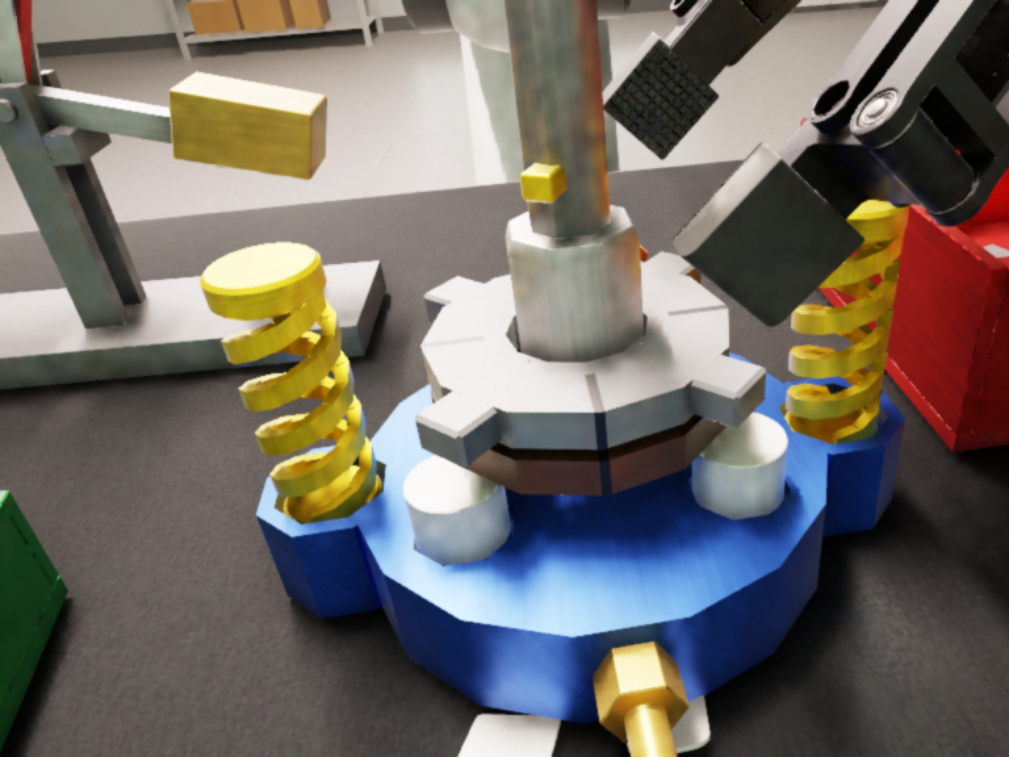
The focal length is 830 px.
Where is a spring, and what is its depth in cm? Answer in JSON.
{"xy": [297, 301], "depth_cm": 14.0}
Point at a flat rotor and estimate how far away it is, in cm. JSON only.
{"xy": [687, 344], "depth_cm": 15.1}
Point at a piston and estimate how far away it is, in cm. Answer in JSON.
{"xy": [728, 467], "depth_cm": 15.0}
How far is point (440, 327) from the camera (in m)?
0.162
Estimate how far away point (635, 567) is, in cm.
14.6
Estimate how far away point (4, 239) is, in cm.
36.7
